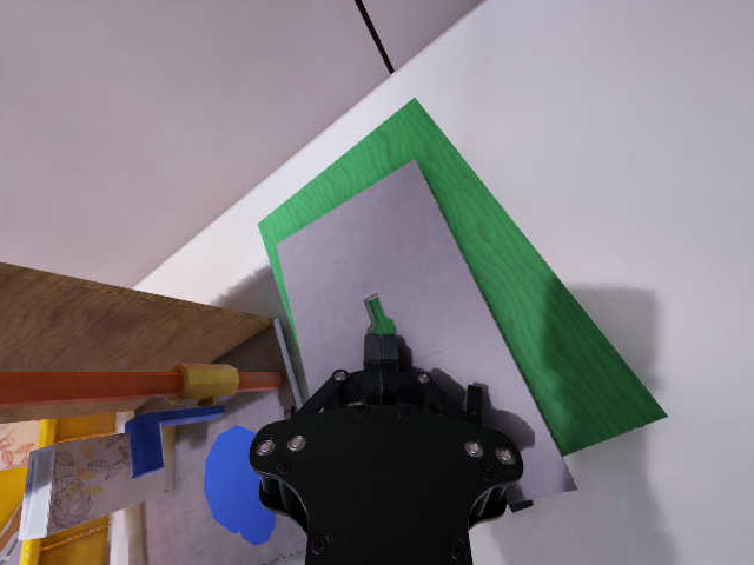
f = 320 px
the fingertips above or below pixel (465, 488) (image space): above
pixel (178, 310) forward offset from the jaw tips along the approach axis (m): 0.053
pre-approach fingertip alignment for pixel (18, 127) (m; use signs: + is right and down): [-0.282, -0.092]
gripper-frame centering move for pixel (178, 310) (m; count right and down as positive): [-0.141, 0.018]
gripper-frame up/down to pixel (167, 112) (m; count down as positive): -0.101
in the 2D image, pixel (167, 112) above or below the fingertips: above
